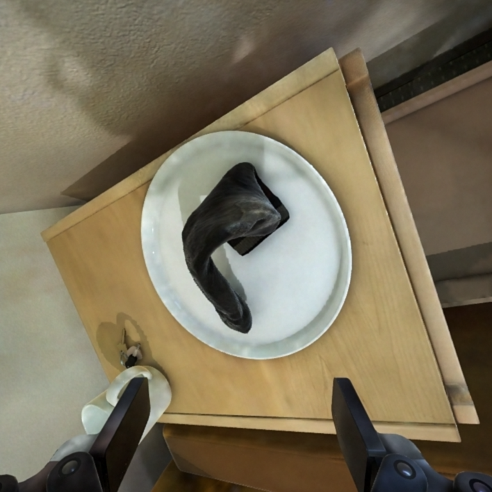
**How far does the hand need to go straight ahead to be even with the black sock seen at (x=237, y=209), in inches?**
Still 3.3 inches.

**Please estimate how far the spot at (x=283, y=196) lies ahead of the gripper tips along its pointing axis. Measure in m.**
The spot at (x=283, y=196): 0.159 metres.

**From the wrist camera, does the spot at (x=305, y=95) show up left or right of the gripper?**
Right, that's it.

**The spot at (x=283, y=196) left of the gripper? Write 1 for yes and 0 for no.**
0

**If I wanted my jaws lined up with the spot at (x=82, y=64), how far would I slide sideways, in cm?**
It comes to 16.9 centimetres to the left.

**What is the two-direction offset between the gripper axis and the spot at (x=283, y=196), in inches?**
You'd move 1.6 inches to the right and 3.4 inches up.

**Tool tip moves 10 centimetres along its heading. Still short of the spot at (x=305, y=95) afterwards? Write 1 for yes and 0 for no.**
1

